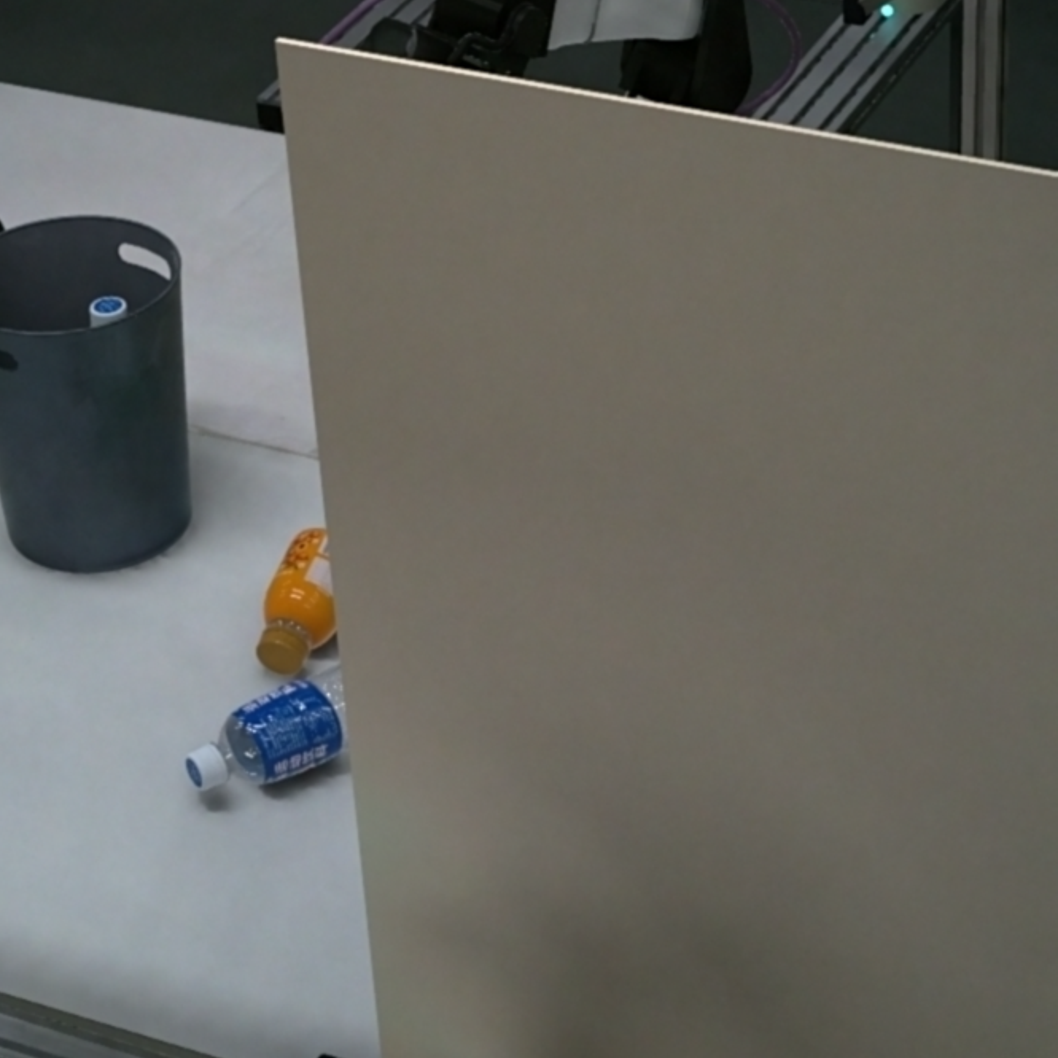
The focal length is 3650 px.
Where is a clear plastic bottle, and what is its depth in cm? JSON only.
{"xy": [276, 737], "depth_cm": 278.0}
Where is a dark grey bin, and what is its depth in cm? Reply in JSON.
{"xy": [40, 390], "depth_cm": 295.0}
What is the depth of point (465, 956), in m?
2.17
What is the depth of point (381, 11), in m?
3.84
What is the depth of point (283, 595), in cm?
292.4
